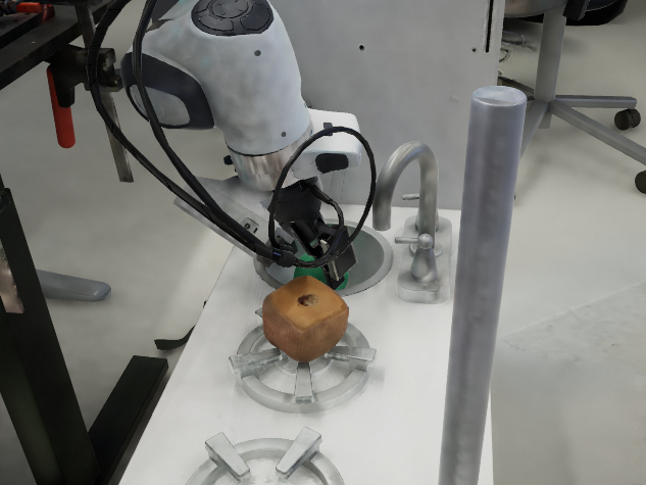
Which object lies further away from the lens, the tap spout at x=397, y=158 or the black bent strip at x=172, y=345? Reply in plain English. The black bent strip, it's more distant.
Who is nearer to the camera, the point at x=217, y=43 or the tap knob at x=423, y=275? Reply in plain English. The point at x=217, y=43 is nearer the lens.
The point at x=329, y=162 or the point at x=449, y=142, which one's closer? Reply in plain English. The closer one is the point at x=329, y=162.
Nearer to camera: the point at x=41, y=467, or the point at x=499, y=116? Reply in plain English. the point at x=499, y=116
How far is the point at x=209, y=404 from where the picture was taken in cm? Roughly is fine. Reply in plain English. It's about 67 centimetres away.
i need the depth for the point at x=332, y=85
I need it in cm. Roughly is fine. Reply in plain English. Close to 88 centimetres.
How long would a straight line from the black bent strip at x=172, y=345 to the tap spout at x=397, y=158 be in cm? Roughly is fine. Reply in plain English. 83 centimetres or so.
